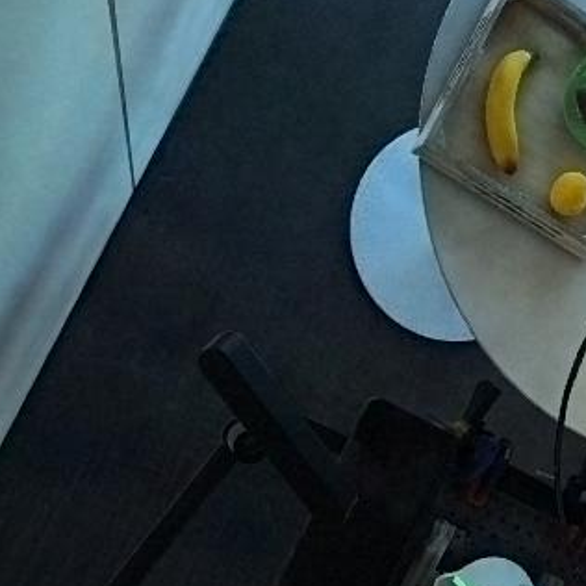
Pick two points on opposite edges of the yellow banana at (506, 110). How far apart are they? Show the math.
True size: about 14.9 cm
Edge pixels: (496, 159), (518, 52)
Size in pixels = sqrt((518 - 496)^2 + (159 - 52)^2) = 109 px
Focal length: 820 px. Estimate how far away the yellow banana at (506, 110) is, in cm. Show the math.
Distance from the camera = focal length * true size / size in pixels = 820 * 14.9 / 109 = 112.1 cm
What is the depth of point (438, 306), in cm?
225.8
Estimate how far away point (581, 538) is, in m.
1.244
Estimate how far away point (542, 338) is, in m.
1.182
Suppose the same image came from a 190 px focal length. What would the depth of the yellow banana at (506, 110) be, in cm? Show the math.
Distance from the camera = focal length * true size / size in pixels = 190 * 14.9 / 109 = 26.0 cm
